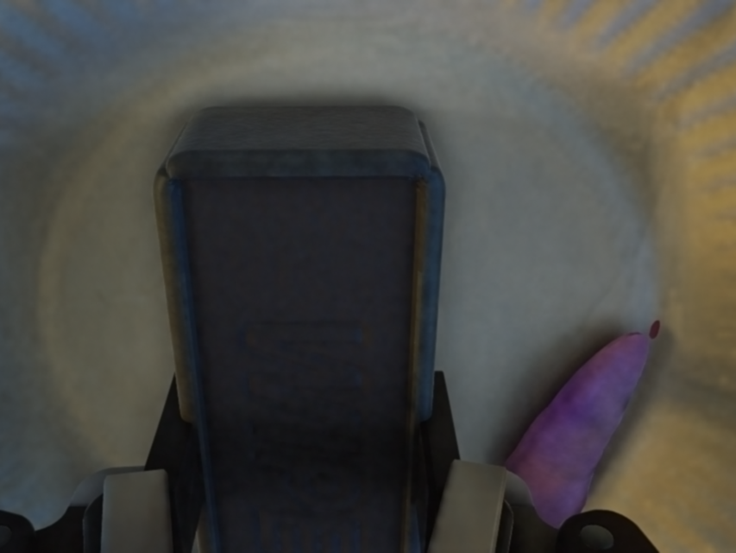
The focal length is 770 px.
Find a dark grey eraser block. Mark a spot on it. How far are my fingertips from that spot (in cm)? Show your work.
Where the fingertips would meet: pixel (310, 399), depth: about 17.6 cm
Dark grey eraser block: pixel (247, 273), depth: about 13.8 cm
Forward = object depth - fingertip depth = 13.8 - 17.6 = -3.8 cm
Right of the fingertips: about -1.0 cm
Down from the fingertips: about -2.9 cm
Total distance = sqrt(forward^2 + right^2 + down^2) = sqrt((-3.8)^2 + (-1.0)^2 + (-2.9)^2) = 4.9 cm
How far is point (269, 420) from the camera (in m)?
0.15
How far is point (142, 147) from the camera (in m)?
0.16
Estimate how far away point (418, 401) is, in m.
0.15
